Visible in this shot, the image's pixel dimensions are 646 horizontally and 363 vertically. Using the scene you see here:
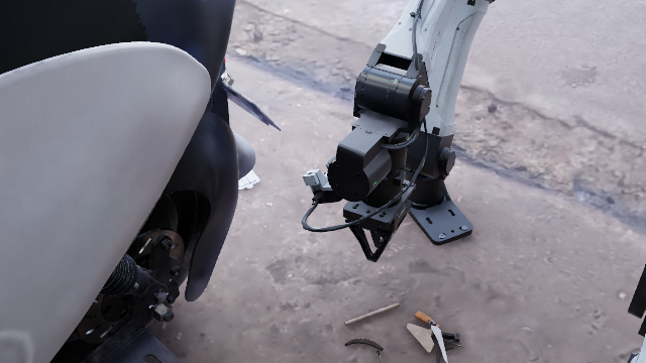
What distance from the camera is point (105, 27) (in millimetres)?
414

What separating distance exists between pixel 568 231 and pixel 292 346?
1.551 ft

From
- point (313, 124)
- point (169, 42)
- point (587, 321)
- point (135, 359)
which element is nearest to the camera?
point (169, 42)

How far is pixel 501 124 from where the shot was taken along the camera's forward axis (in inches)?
51.20

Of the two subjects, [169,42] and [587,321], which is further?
[587,321]

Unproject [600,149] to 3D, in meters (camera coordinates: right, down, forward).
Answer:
(0.488, -0.056, 1.234)

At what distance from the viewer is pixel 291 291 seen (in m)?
0.99

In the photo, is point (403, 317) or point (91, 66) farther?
point (403, 317)

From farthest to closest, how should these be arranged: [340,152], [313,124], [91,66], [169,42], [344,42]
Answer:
[344,42], [313,124], [340,152], [169,42], [91,66]

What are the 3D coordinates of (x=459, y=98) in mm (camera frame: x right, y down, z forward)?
(266, -162, 1363)

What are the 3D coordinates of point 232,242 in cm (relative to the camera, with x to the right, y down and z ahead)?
(-13.7, 9.3, 106.4)

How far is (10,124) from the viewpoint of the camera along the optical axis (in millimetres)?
370

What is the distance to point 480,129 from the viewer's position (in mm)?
1296

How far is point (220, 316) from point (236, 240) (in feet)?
0.47

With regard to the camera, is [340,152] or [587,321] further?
[587,321]

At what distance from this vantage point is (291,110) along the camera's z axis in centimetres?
133.8

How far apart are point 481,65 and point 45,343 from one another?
112.8 centimetres

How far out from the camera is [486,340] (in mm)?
918

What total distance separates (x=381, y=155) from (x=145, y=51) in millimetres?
428

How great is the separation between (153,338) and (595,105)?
96.3 cm

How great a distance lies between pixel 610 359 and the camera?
890mm

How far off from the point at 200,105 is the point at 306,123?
78.3 cm

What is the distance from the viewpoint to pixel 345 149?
0.80 metres
